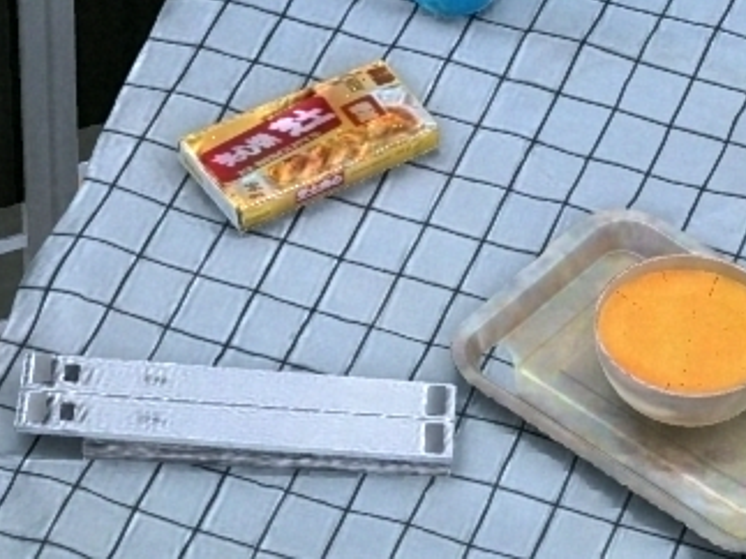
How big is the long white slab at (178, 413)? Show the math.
Real size ≈ 25.7 cm
Edge pixels: (18, 402), (452, 434)
Size in pixels = √((452 − 18)² + (434 − 402)²) = 435 px
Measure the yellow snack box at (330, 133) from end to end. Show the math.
Real size ≈ 15.2 cm
Edge pixels: (203, 188), (415, 97)
Size in pixels = √((415 − 203)² + (188 − 97)²) = 231 px
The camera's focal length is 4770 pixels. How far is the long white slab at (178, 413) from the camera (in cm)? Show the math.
Distance from the camera = focal length × real size / size in pixels = 4770 × 25.7 / 435 = 281.8 cm
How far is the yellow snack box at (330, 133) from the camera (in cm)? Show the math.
Distance from the camera = focal length × real size / size in pixels = 4770 × 15.2 / 231 = 313.9 cm
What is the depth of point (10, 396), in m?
2.85
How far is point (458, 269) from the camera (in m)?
2.94
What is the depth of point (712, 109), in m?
3.06
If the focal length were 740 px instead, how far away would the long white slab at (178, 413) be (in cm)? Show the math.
Distance from the camera = focal length × real size / size in pixels = 740 × 25.7 / 435 = 43.7 cm
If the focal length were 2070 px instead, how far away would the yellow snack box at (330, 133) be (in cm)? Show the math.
Distance from the camera = focal length × real size / size in pixels = 2070 × 15.2 / 231 = 136.2 cm
